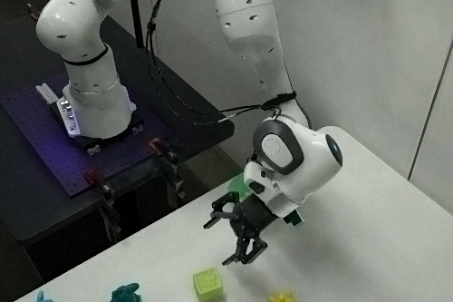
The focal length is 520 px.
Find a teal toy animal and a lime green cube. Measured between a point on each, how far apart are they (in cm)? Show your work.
Teal toy animal: at (121, 297), depth ≈ 106.2 cm
Lime green cube: at (203, 285), depth ≈ 115.6 cm
Offset in the image plane ≈ 15.1 cm
Depth offset = 115.6 - 106.2 = 9.4 cm
Total distance = sqrt(offset in the image plane^2 + depth offset^2) = sqrt(15.1^2 + 9.4^2) = 17.8 cm
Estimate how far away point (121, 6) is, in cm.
272.1
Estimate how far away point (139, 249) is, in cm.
127.4
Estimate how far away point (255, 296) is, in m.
1.21
